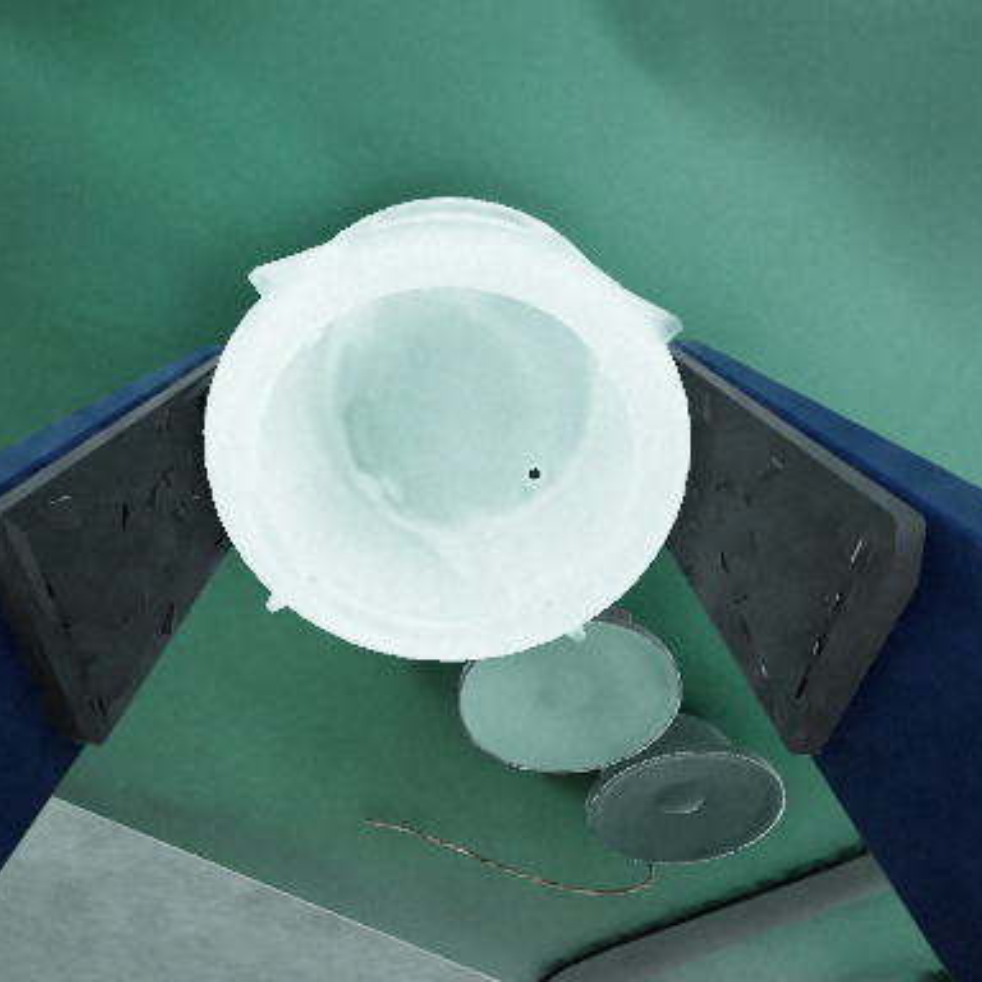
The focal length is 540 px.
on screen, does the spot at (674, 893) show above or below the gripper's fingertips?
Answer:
In the photo, the spot at (674, 893) is below the gripper's fingertips.
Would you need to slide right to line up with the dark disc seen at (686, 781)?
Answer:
yep
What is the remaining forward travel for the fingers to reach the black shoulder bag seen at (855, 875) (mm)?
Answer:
23 mm in the pointing direction.
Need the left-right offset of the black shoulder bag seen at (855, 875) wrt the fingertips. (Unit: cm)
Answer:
Roughly 14.1 cm to the right.
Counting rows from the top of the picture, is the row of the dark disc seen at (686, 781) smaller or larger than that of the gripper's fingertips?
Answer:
The row number is larger for the dark disc seen at (686, 781).
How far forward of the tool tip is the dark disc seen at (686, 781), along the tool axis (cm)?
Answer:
Roughly 1.0 cm ahead of the tips.
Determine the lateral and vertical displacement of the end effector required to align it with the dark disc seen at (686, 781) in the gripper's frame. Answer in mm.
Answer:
The gripper should go 65 mm to the right and 104 mm down.
